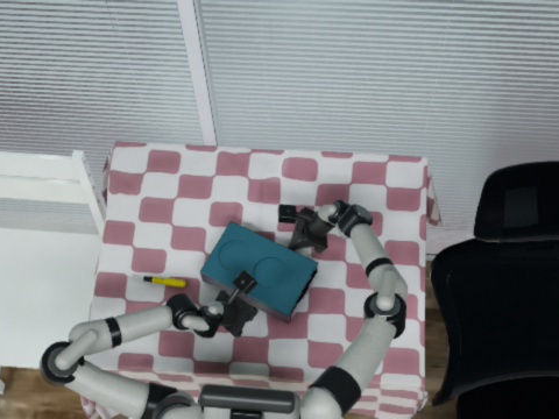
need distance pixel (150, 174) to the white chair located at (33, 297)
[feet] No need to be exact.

2 feet

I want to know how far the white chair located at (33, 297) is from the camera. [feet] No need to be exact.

10 feet

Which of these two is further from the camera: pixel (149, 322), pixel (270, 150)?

pixel (270, 150)

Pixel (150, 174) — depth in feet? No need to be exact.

9 feet

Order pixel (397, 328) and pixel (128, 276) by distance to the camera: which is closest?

pixel (397, 328)

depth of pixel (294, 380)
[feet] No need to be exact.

8 feet

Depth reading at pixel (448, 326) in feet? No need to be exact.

9 feet

